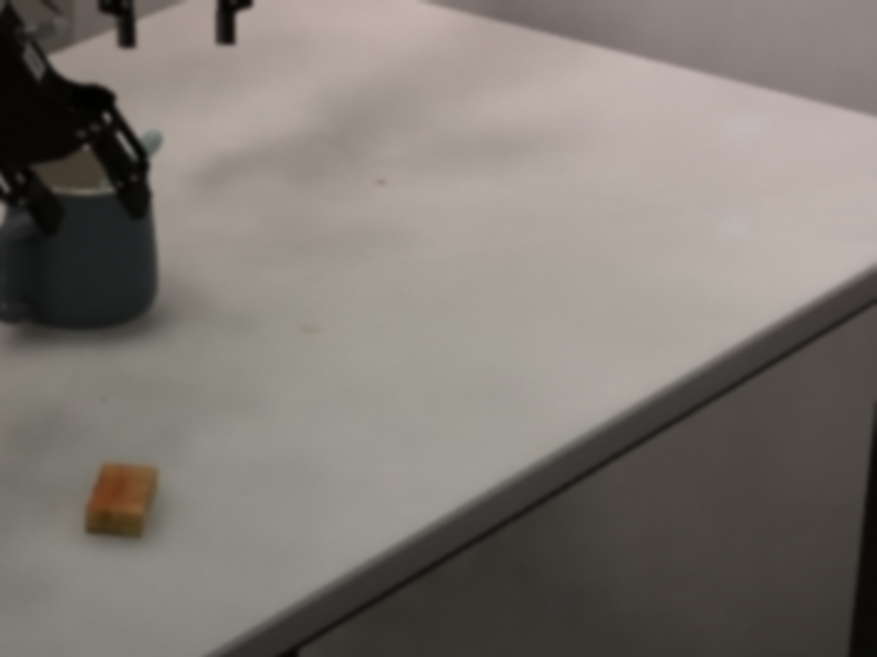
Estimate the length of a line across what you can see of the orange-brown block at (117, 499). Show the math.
Actual size ≈ 3.2 cm
Edge pixels: (90, 497), (152, 503)
Size in pixels = √((152 − 90)² + (503 − 497)²) = 62 px
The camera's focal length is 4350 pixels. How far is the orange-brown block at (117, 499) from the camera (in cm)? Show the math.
Depth = focal length × actual size ÷ size in pixels = 4350 × 3.2 ÷ 62 = 224.5 cm
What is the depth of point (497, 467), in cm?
229.8
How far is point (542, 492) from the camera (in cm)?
232.2
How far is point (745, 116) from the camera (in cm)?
281.1
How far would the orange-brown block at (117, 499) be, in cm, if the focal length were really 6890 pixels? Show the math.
Depth = focal length × actual size ÷ size in pixels = 6890 × 3.2 ÷ 62 = 355.6 cm
